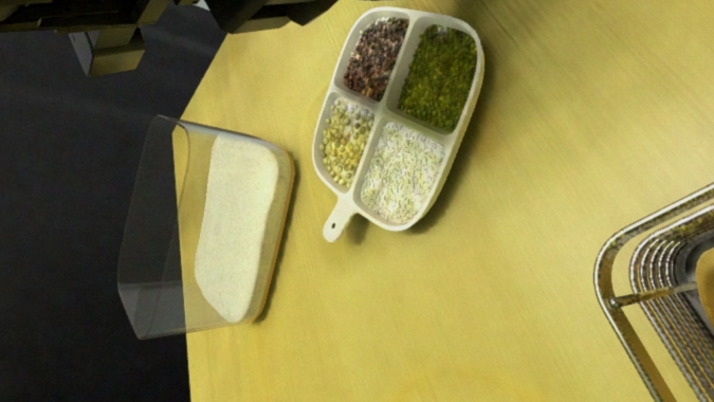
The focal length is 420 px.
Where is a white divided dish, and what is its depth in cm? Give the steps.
Location: (422, 19)
Opposite edges: (361, 214), (430, 12)
Size in pixels = sqrt((430 - 361)**2 + (214 - 12)**2) = 213 px
Actual size ~ 16.5 cm
Depth = focal length * actual size / size in pixels = 420 * 16.5 / 213 = 32.5 cm
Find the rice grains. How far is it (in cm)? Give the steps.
Location: (374, 180)
Opposite edges: (365, 205), (382, 165)
Size in pixels = sqrt((382 - 365)**2 + (205 - 165)**2) = 43 px
Actual size ~ 3.6 cm
Depth = focal length * actual size / size in pixels = 420 * 3.6 / 43 = 35.2 cm
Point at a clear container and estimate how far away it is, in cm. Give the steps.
Location: (234, 202)
Opposite edges: (180, 334), (226, 129)
Size in pixels = sqrt((226 - 180)**2 + (334 - 129)**2) = 210 px
Actual size ~ 19.7 cm
Depth = focal length * actual size / size in pixels = 420 * 19.7 / 210 = 39.4 cm
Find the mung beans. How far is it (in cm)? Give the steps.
Location: (405, 102)
Opposite edges: (406, 113), (420, 72)
Size in pixels = sqrt((420 - 406)**2 + (113 - 72)**2) = 43 px
Actual size ~ 3.3 cm
Depth = focal length * actual size / size in pixels = 420 * 3.3 / 43 = 32.2 cm
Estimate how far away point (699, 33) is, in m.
0.204
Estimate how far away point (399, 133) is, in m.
0.328
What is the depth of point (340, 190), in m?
0.365
